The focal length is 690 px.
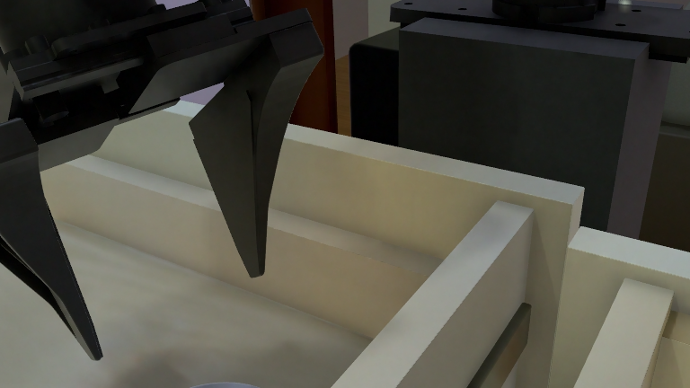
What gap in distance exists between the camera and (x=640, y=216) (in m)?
0.522

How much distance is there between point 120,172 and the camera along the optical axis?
1.488ft

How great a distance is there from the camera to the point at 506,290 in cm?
30.0

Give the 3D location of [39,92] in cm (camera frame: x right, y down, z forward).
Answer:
(-9.1, -3.0, 20.5)

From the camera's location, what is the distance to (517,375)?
35.6 cm

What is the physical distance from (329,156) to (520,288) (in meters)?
0.118

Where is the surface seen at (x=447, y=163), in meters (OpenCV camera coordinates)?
(0.051, -0.015, 0.339)

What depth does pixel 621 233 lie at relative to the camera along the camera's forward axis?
1.504 feet

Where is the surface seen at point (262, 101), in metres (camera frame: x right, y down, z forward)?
(-0.030, -0.034, 0.253)

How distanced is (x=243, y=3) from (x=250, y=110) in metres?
0.041

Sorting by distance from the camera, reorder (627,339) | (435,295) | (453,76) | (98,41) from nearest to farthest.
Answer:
(98,41), (627,339), (435,295), (453,76)

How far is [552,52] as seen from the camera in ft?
1.246

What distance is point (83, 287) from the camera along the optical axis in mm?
428

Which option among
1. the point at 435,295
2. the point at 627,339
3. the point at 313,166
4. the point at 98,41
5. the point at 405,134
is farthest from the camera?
the point at 405,134

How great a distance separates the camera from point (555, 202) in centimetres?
30.3

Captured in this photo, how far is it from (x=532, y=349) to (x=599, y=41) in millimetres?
177

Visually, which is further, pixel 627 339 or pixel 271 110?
pixel 271 110

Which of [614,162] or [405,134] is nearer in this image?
[614,162]

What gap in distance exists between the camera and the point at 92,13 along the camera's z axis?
0.228 metres

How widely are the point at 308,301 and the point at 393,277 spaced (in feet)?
0.215

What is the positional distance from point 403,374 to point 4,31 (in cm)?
17.6

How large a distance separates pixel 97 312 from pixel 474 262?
242 mm

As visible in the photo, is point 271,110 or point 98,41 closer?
point 98,41
